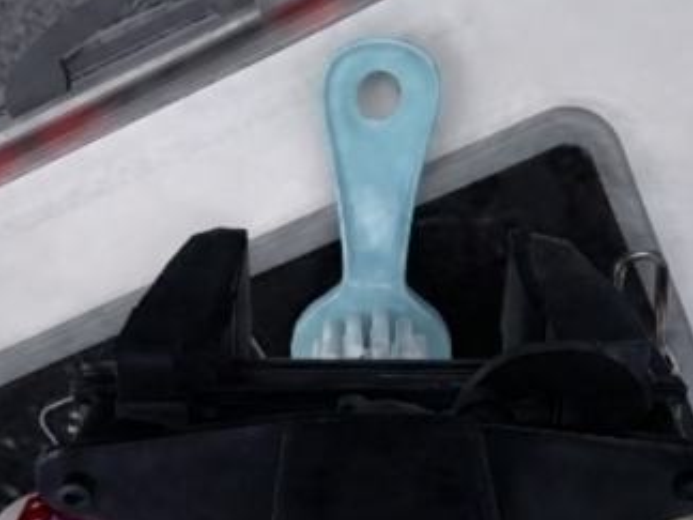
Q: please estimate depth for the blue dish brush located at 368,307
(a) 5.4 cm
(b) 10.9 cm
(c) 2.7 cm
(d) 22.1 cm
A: d
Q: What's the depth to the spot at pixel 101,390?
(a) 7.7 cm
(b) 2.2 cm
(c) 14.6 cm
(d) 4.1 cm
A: c
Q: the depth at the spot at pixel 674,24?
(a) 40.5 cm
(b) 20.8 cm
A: b
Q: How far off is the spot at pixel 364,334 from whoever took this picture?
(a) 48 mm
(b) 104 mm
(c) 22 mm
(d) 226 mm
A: d
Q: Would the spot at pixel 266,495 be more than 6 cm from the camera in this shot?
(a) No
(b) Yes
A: b
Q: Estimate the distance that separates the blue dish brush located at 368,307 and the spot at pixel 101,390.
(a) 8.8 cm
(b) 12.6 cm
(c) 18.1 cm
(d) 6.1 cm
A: a
